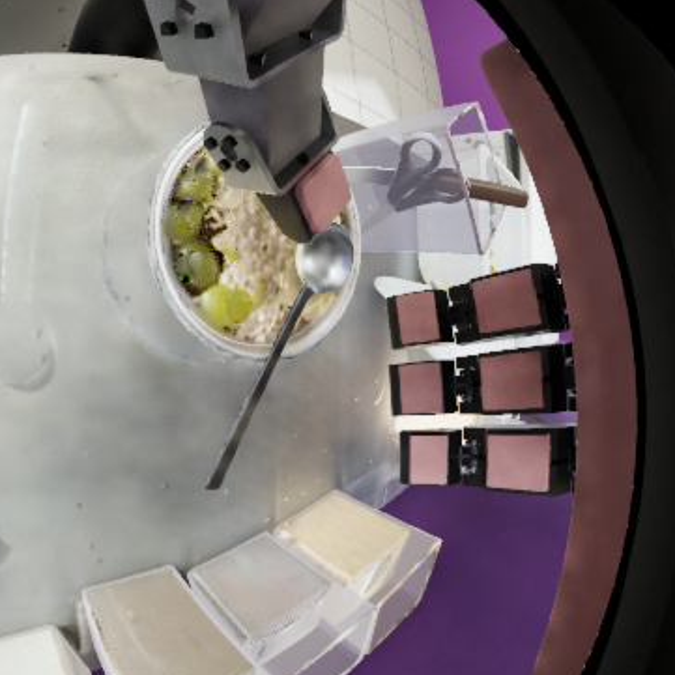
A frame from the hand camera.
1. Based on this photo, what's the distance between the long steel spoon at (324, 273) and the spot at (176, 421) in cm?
13.5 centimeters
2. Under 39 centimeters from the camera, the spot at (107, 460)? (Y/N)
Y
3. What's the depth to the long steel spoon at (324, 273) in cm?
18.8 centimeters
